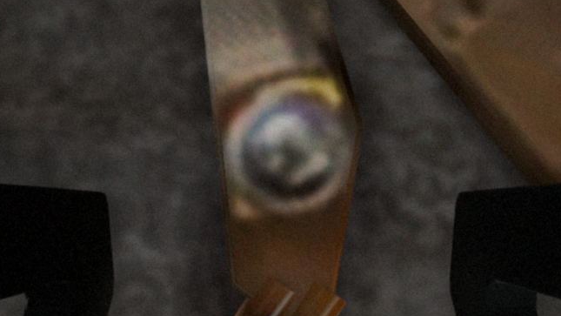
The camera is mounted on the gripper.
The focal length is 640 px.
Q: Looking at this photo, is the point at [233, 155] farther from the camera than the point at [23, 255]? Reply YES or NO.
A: YES
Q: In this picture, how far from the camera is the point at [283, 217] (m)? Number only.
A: 0.091
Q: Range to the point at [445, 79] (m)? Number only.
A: 0.100
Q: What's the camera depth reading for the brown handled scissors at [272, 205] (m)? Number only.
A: 0.091
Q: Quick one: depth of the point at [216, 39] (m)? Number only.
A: 0.094
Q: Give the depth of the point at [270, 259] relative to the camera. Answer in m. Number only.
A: 0.090
